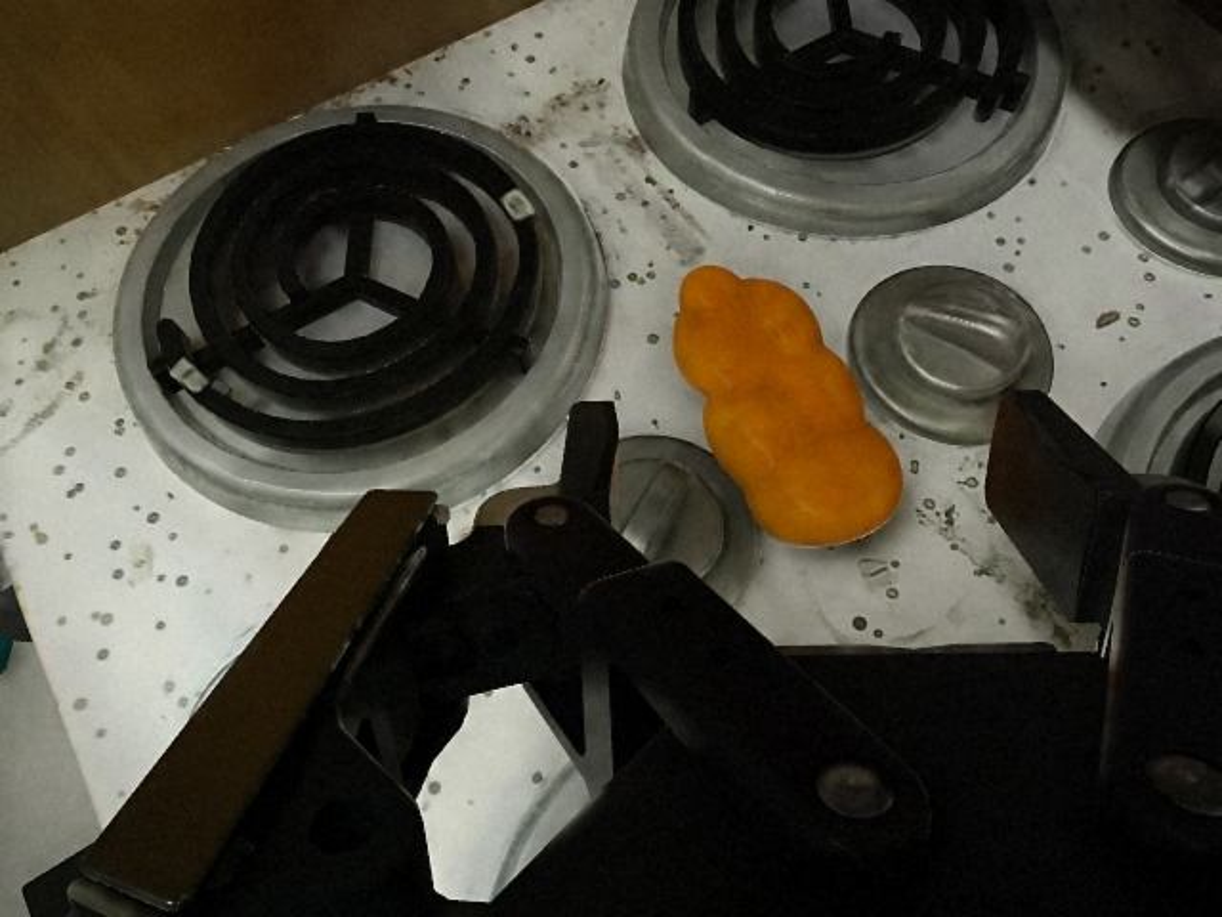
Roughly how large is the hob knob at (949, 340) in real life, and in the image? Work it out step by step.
True span ≈ 3.4 cm
Opposite edges: (892, 340), (1032, 340)
Span in the image = 1032 − 892 = 140 px
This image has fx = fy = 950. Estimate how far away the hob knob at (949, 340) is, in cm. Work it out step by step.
Distance = focal length × true span / span in the image = 950 × 3.4 / 140 = 23.1 cm
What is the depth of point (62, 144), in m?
0.266
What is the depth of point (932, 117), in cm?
27.0
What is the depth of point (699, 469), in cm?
24.0
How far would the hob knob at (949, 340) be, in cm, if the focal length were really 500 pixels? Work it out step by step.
Distance = focal length × true span / span in the image = 500 × 3.4 / 140 = 12.1 cm
